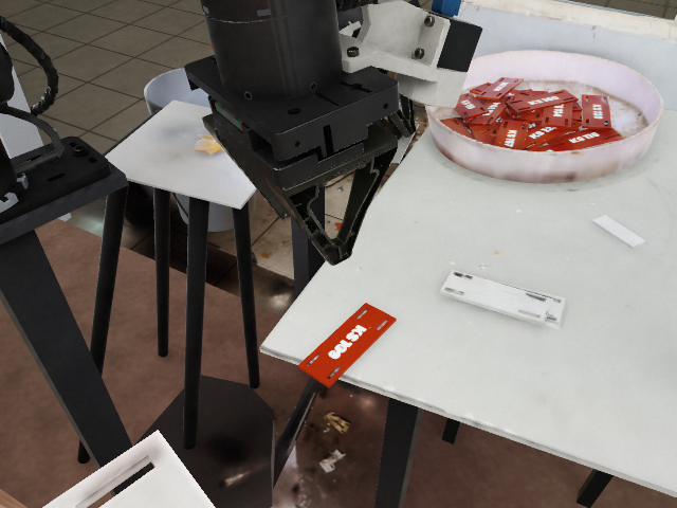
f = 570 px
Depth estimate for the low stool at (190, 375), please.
Roughly 77.7 centimeters from the viewpoint.

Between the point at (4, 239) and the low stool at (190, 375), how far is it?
That's roughly 37.5 centimeters.

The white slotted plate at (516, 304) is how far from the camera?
Close to 40.6 centimeters.

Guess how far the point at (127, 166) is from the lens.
59.4 centimeters or so.

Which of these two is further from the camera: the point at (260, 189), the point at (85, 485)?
The point at (260, 189) is further away.

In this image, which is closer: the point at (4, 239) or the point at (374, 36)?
The point at (374, 36) is closer.

